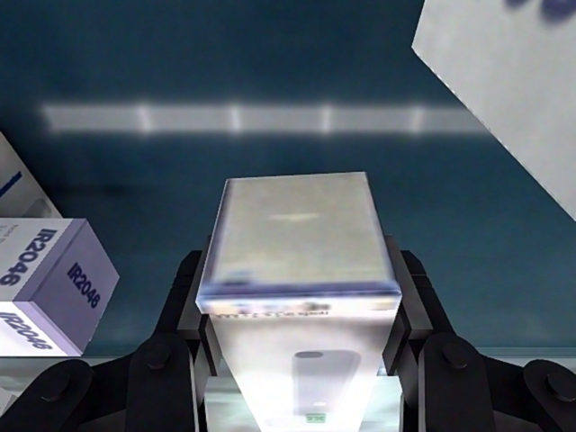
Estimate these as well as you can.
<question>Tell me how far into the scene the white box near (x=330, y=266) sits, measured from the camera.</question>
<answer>76 mm.</answer>
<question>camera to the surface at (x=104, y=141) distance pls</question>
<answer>181 mm.</answer>
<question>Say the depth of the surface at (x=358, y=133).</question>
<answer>178 mm.</answer>
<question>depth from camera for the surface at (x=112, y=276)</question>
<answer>177 mm.</answer>
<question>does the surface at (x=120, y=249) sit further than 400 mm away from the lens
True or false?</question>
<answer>False.</answer>
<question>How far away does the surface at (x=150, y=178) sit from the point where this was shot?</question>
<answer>199 mm.</answer>
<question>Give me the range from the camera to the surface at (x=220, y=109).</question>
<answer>168 mm.</answer>
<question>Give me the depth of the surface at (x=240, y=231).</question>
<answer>87 mm.</answer>
